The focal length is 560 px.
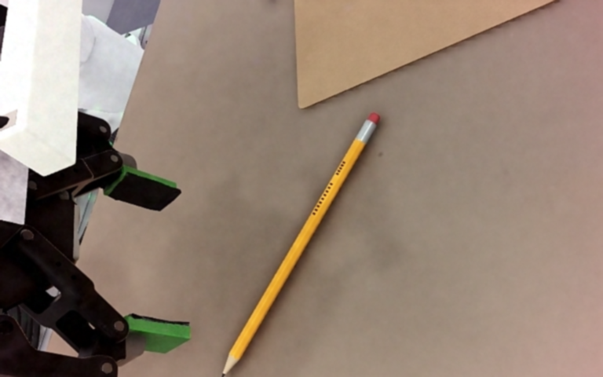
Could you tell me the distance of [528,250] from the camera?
0.870ft

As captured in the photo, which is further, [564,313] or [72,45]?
[564,313]

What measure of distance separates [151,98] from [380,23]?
23.1 cm

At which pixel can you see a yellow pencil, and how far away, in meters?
[366,133], 0.341 meters

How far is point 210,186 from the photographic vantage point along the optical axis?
16.26 inches

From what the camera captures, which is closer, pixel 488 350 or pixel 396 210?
pixel 488 350

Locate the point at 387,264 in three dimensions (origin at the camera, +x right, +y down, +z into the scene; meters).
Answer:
(0.047, 0.041, 0.305)

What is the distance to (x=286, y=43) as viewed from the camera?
1.409 feet

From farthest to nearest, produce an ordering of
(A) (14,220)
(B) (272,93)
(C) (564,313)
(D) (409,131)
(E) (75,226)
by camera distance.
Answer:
(B) (272,93), (D) (409,131), (E) (75,226), (C) (564,313), (A) (14,220)

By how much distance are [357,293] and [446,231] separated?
0.194 ft

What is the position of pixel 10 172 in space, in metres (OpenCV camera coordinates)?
(-0.114, -0.006, 0.219)

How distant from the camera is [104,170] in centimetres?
29.6

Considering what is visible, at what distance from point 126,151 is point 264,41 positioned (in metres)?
0.158

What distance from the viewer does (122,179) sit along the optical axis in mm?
311

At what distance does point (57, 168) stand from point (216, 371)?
0.213 metres

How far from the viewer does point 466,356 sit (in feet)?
0.859

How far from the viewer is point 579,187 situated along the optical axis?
0.264 metres

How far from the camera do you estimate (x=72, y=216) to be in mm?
271
